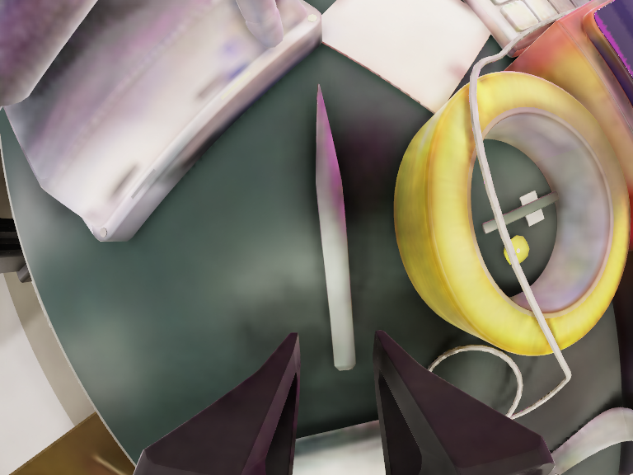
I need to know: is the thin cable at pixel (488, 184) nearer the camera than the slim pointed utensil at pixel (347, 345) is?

Yes

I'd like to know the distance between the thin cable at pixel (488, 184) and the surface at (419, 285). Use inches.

2.1 inches

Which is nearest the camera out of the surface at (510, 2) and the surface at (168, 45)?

The surface at (168, 45)

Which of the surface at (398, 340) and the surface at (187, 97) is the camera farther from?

The surface at (398, 340)

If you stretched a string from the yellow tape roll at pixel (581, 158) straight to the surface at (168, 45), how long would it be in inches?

6.6 inches

